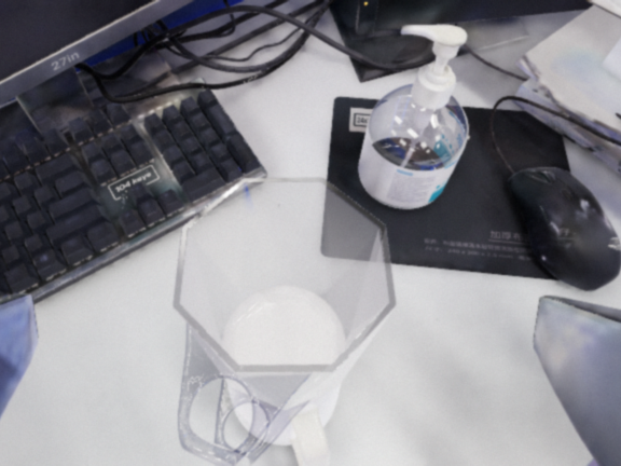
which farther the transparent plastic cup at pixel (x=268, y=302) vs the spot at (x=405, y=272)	the spot at (x=405, y=272)
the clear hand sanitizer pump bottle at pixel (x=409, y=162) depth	15.2 in
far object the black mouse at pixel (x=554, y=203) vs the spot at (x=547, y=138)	the spot at (x=547, y=138)
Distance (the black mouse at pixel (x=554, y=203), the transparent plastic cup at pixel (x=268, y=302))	11.3 in
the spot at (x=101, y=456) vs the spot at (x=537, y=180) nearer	the spot at (x=101, y=456)
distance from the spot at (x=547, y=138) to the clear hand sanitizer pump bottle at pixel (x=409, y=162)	8.2 in
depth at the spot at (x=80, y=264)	15.0 in
